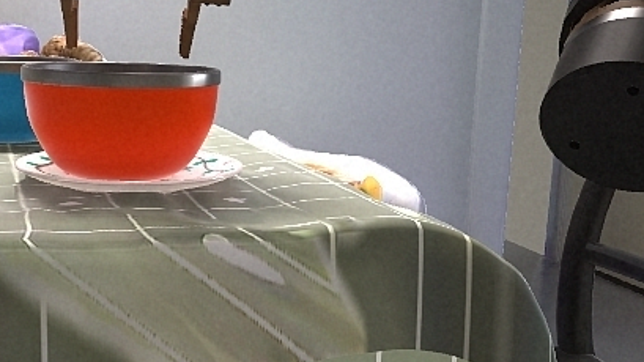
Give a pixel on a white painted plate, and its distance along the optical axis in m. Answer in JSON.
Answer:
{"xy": [41, 166], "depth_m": 0.556}

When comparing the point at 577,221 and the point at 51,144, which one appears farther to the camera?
the point at 577,221

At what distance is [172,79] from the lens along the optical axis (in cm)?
50.6

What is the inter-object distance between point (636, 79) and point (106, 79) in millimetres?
283

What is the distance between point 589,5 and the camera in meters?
0.37

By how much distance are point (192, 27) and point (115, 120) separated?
0.15m

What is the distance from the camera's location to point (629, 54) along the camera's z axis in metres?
0.33

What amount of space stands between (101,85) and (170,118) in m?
0.04

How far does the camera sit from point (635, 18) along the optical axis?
343 mm

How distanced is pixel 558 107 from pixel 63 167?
0.999 feet

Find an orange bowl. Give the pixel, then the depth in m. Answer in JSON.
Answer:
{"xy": [73, 115], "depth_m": 0.500}

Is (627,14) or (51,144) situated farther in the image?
(51,144)

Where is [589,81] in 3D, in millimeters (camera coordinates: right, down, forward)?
(97, -36, 337)

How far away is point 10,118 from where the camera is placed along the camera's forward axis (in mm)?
692

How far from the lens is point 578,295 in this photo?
3.785 ft

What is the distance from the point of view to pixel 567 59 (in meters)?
0.35

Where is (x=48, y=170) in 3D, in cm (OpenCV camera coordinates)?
(-17.1, -0.6, 54.7)

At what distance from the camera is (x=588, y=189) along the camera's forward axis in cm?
114.1
